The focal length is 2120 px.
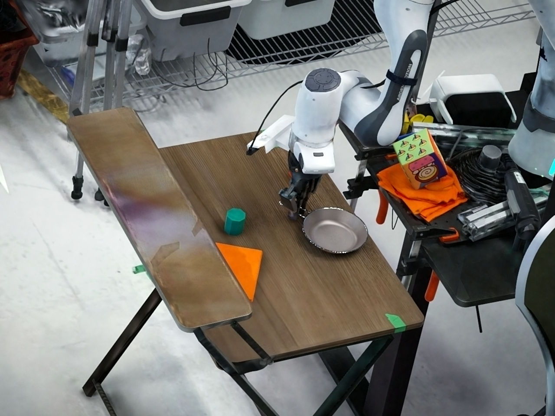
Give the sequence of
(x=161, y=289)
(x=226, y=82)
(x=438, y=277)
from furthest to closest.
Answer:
(x=226, y=82), (x=438, y=277), (x=161, y=289)

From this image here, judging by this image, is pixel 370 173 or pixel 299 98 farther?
pixel 370 173

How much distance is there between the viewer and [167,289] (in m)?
3.967

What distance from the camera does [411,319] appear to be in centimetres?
419.3

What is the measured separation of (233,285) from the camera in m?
3.997

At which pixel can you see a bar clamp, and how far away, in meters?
(435, 231), 4.301 meters

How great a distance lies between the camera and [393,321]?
418.1 centimetres

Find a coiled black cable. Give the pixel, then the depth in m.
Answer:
[465, 162], 4.464 m

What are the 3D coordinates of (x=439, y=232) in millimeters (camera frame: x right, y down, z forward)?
(330, 50, 4308)

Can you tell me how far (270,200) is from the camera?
14.433 feet

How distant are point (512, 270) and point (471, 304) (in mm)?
138

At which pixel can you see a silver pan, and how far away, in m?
[344,236], 4.347 m

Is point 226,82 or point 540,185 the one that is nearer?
point 540,185

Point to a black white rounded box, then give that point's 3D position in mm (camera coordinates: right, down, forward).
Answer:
(465, 108), at (404, -214, 4552)

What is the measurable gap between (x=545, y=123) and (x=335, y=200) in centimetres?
46.3

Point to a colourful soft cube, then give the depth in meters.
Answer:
(427,165), 4.368 meters

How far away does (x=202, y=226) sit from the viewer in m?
4.109

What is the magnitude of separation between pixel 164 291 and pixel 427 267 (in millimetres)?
776

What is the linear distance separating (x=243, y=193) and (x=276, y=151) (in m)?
0.162

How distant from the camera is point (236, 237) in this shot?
14.100ft

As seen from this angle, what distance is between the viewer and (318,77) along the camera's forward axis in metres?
4.135

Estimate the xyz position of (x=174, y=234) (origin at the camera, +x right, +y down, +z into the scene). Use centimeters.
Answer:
(-19.9, 5.1, 408.3)
